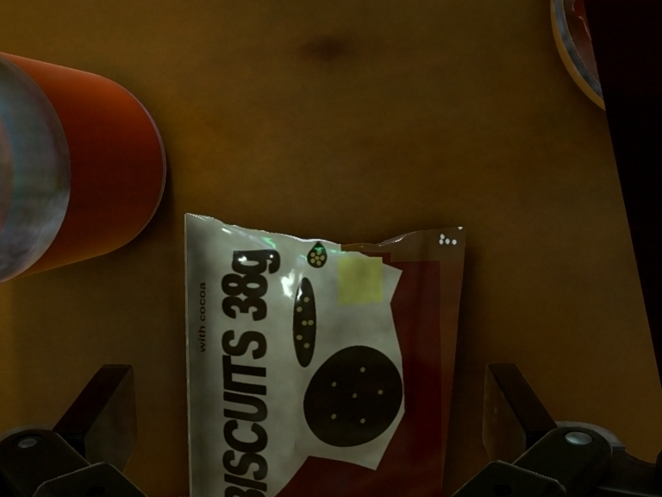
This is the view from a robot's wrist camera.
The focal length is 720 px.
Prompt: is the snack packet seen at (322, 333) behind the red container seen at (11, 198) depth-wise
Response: yes

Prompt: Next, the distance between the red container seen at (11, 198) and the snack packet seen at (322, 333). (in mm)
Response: 76

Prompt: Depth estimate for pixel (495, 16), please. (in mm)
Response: 190

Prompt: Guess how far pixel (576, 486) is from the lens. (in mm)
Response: 117

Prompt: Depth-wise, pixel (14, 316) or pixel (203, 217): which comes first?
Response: pixel (203, 217)

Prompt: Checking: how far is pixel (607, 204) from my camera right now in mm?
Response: 191

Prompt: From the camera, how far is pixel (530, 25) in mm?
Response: 189

